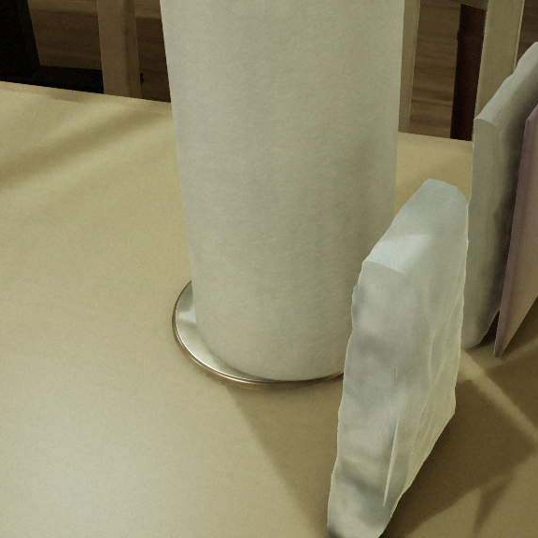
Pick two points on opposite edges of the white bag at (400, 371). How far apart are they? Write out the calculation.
Physical size ~ 20.1 cm
Endpoints: (381, 534), (424, 182)
Apparent size = sqrt((424 - 381)**2 + (534 - 182)**2) = 355 px
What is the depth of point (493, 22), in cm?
103.8
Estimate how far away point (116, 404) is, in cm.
68.8
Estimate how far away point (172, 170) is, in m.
0.905
